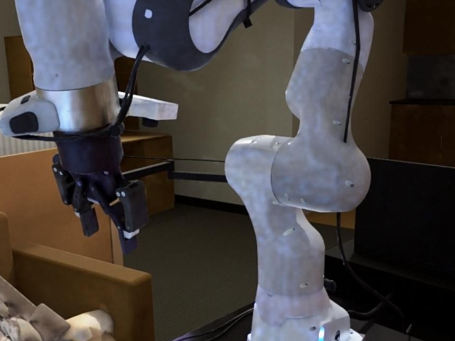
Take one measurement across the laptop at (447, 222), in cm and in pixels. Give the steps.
Physical span: about 25.5 cm
Edge pixels: (441, 275), (454, 167)
Span in the image = sqrt((454 - 441)^2 + (275 - 167)^2) = 109 px
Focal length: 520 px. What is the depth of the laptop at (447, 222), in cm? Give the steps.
Depth = focal length * physical span / span in the image = 520 * 25.5 / 109 = 121.7 cm
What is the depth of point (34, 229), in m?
2.095
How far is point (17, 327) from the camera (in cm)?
147.8
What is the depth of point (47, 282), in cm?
181.0
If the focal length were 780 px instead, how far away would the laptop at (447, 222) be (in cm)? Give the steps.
Depth = focal length * physical span / span in the image = 780 * 25.5 / 109 = 182.5 cm
